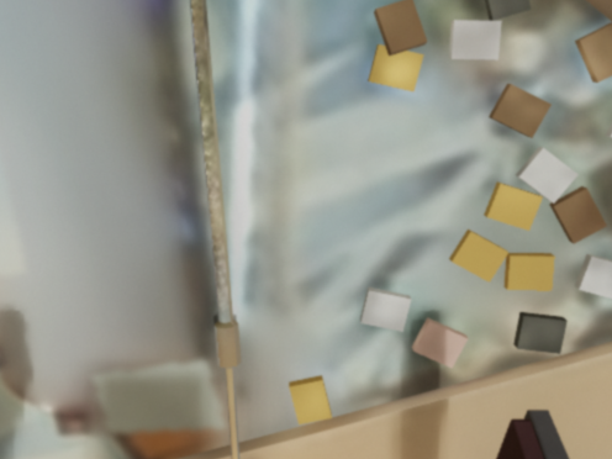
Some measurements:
sensor-to-loose chip located at [531, 273] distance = 15.8 centimeters
TCP lateral offset to the loose chip located at [531, 273] = 6.9 centimeters to the right
the thin skewer distance along gripper axis = 5.0 centimeters
pixel [586, 191] lateral side vs the fingertips = Right
left or right from the jaws to pixel [485, 58] = Right
the thin skewer horizontal offset from tool tip = 0.6 centimeters to the left
